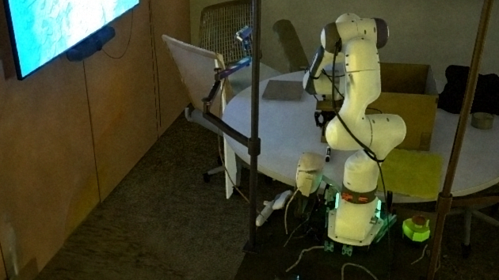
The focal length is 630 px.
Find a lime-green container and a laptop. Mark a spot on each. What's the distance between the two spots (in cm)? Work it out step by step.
Lime-green container: pixel (419, 238), depth: about 206.6 cm
Laptop: pixel (294, 91), depth: about 328.7 cm
Offset in the image plane: about 63.5 cm
Depth offset = 328.7 - 206.6 = 122.1 cm
Total distance = sqrt(offset in the image plane^2 + depth offset^2) = sqrt(63.5^2 + 122.1^2) = 137.6 cm
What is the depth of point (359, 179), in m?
2.026
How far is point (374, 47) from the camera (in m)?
1.951
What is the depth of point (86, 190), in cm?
354.5
